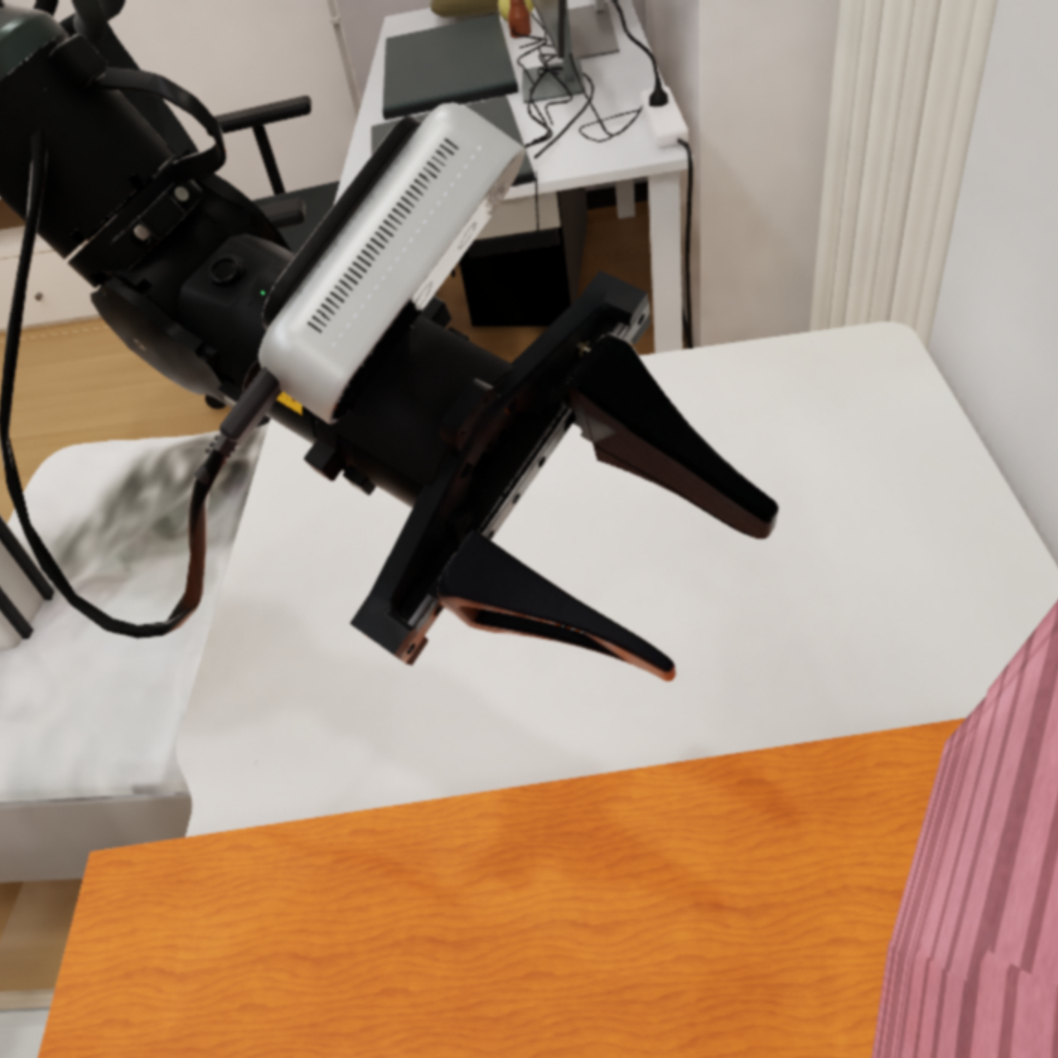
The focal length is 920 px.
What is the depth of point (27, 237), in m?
0.305
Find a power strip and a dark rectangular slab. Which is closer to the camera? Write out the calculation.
Power strip: pixel (668, 127), depth ≈ 149.7 cm
Dark rectangular slab: pixel (484, 63), depth ≈ 189.8 cm
Depths: 149.7 < 189.8
Answer: power strip
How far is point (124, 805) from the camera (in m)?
1.043
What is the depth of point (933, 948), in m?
0.190
